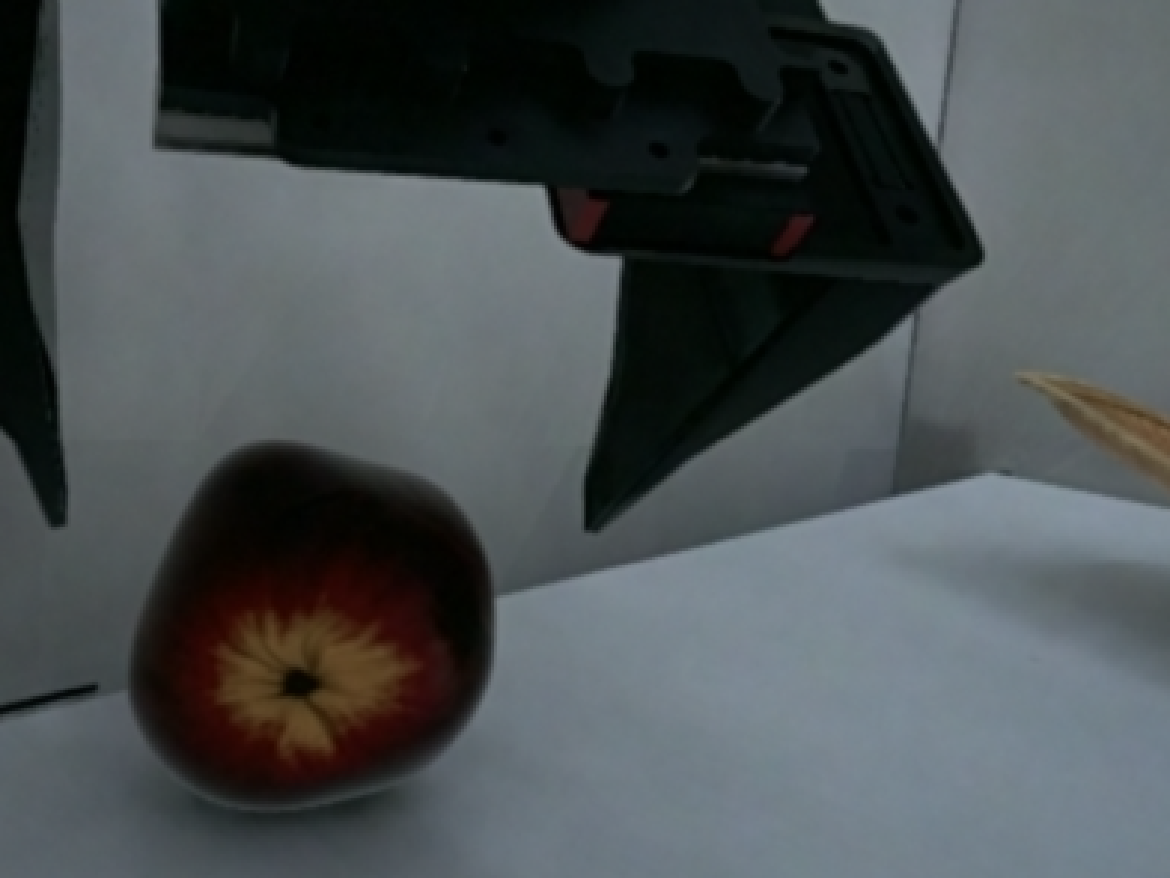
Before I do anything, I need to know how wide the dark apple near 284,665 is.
63 millimeters
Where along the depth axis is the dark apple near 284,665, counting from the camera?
195 millimeters
